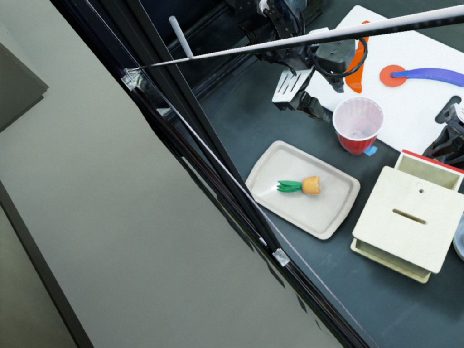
Measured from the camera, the farther of the wooden box and the blue handled utensil at 400,76 is the blue handled utensil.
The distance of the wooden box at 415,227 from the blue handled utensil at 400,76 is about 382 mm.
The width of the cup at 354,117 is 105 mm.
The toy carrot at 309,183 appears at a camera distance of 897 mm.
A straight line from the cup at 354,117 to the toy carrot at 309,183 would be 176 mm long.
